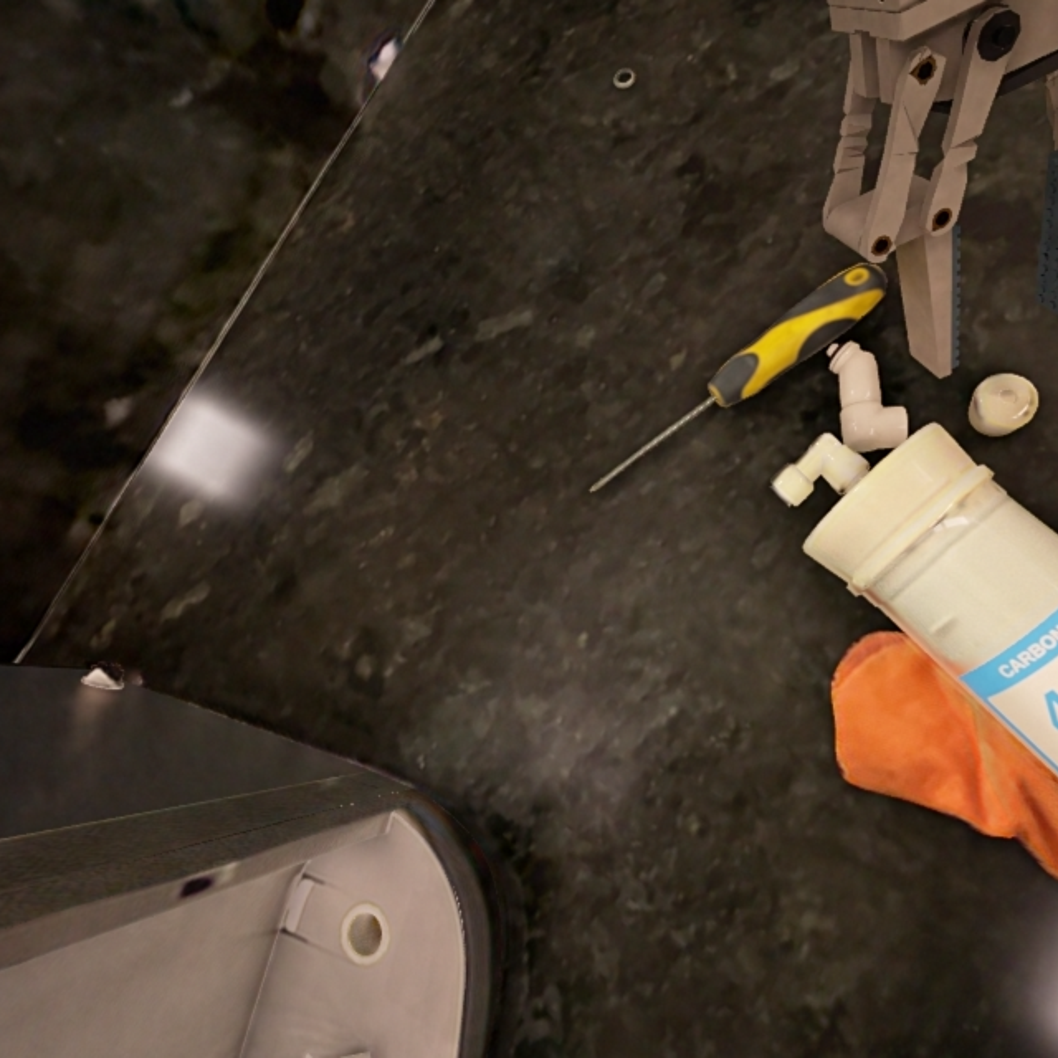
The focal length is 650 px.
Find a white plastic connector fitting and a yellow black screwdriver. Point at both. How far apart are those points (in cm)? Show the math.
White plastic connector fitting: pixel (857, 407), depth ≈ 26.5 cm
Yellow black screwdriver: pixel (827, 324), depth ≈ 27.3 cm
Gap in the image plane ≈ 3.8 cm
Depth gap = 27.3 − 26.5 = 0.8 cm
Distance = √(gap in the image plane² + depth gap²) = √(3.8² + 0.8²) = 3.9 cm
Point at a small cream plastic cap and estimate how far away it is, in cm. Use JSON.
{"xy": [1015, 402], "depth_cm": 24.8}
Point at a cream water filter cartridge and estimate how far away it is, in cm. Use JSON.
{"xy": [906, 528], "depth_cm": 20.8}
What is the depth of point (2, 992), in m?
0.150
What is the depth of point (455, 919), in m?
0.231
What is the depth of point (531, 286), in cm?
34.1
